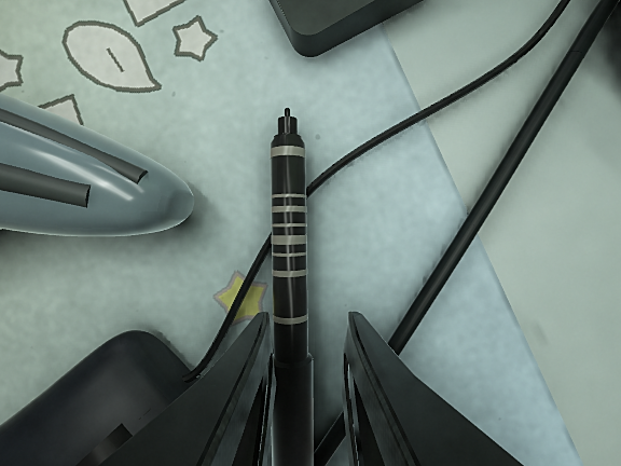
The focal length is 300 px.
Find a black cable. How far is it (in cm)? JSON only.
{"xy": [463, 235], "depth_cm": 11.0}
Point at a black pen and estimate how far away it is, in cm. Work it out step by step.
Location: (288, 374)
Opposite edges: (273, 287), (307, 286)
Apparent size = sqrt((307 - 273)^2 + (287 - 286)^2) = 34 px
Actual size: about 1.2 cm
Distance from the camera = focal length * actual size / apparent size = 300 * 1.2 / 34 = 10.6 cm
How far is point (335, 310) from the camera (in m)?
0.12
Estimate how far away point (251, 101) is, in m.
0.12
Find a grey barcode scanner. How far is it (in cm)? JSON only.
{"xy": [0, 166], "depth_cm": 7.6}
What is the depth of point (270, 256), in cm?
11.9
